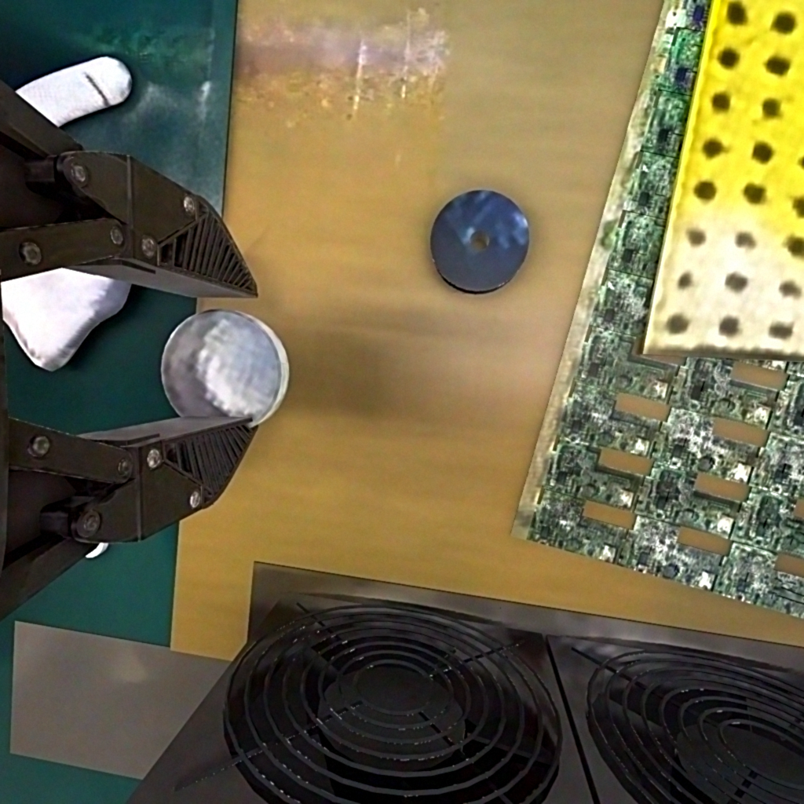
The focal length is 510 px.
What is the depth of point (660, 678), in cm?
22.4
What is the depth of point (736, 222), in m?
0.20
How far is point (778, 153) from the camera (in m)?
0.20
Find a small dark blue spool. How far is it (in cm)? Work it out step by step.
Position in the image: (506, 245)
Edge pixels: (479, 190), (479, 294)
Size in pixels = 294 − 190 = 104 px
Physical size ≈ 4.2 cm
Distance from the camera = focal length × physical size / size in pixels = 510 × 4.2 / 104 = 20.6 cm
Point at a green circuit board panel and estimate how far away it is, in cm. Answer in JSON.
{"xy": [766, 528], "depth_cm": 21.8}
